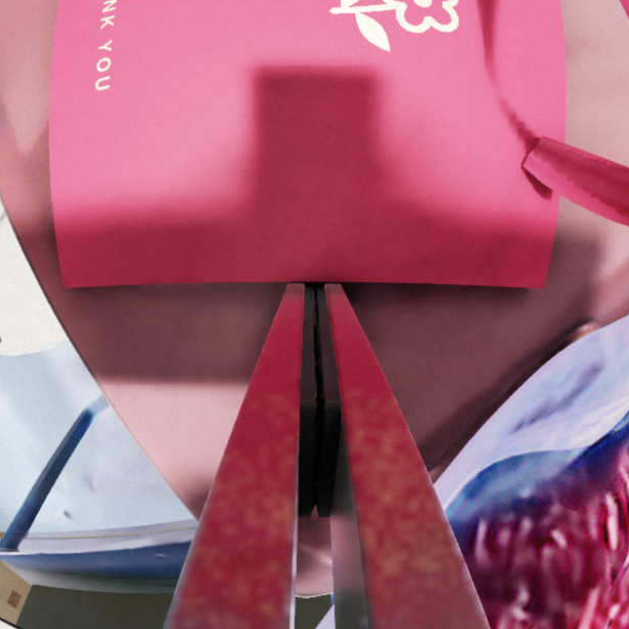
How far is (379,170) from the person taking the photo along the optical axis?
7.6 centimetres

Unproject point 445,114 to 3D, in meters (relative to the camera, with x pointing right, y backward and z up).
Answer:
(0.030, -0.071, 0.046)

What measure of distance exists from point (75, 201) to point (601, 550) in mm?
172

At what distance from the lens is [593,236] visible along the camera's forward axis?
0.294 feet

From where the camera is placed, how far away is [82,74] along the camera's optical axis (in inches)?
2.38

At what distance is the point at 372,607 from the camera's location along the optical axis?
0.059 ft

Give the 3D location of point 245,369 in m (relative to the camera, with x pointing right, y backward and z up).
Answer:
(-0.019, -0.098, -0.015)

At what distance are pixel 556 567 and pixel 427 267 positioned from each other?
0.322 ft

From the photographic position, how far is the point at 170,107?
0.067 m

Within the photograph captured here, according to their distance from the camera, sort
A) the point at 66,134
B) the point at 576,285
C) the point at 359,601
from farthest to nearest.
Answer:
the point at 576,285 > the point at 66,134 > the point at 359,601

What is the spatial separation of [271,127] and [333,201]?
0.021 metres

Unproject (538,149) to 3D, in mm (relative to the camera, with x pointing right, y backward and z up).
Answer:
(56, -72, 41)

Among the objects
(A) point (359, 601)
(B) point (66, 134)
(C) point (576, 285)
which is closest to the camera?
(A) point (359, 601)

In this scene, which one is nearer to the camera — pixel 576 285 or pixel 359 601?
pixel 359 601

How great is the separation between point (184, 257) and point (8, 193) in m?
0.060

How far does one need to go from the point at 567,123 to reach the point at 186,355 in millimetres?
128

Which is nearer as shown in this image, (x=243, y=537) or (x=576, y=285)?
(x=243, y=537)

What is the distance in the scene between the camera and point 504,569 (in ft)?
0.270

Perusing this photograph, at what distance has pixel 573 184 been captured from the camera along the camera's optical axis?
65mm

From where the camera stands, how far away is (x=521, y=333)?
10.0 centimetres

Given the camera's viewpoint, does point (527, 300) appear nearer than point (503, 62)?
No

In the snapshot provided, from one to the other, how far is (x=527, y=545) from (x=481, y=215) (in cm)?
9.7

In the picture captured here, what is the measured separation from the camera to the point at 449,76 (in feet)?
0.222
